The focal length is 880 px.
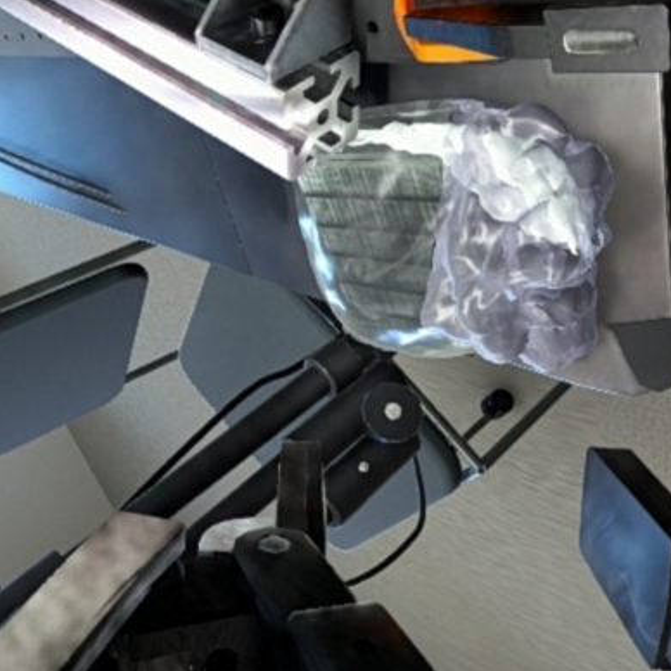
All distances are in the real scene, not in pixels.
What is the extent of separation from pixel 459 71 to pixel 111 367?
109.3 cm

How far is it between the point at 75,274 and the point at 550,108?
2.711ft

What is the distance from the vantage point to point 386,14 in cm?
30.8

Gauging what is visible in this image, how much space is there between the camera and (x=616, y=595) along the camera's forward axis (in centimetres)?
15.1

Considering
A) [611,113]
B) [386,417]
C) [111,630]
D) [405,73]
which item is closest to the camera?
[111,630]

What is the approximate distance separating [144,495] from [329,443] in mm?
89

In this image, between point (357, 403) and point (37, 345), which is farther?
point (37, 345)

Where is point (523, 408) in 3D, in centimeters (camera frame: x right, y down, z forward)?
(35.7, 14.1, 171.0)

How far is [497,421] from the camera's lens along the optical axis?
1.794m

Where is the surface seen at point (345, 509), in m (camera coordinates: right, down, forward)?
(0.004, 0.080, 0.406)

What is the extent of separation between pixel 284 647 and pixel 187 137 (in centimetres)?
41.3

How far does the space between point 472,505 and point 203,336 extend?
0.932 meters

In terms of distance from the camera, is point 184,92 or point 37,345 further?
point 37,345

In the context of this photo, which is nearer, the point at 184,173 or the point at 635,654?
the point at 184,173

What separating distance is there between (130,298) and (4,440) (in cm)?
39.4

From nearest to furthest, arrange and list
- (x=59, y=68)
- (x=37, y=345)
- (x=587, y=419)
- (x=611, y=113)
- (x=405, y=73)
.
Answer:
(x=611, y=113) < (x=405, y=73) < (x=59, y=68) < (x=37, y=345) < (x=587, y=419)

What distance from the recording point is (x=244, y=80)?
319 millimetres

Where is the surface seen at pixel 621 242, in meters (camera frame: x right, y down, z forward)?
(0.097, -0.031, 0.307)

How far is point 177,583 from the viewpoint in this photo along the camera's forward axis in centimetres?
11.2

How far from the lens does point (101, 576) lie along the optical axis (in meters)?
0.104

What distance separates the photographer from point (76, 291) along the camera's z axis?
1.029 meters

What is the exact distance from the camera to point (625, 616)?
14.7cm

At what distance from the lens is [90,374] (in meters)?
1.301
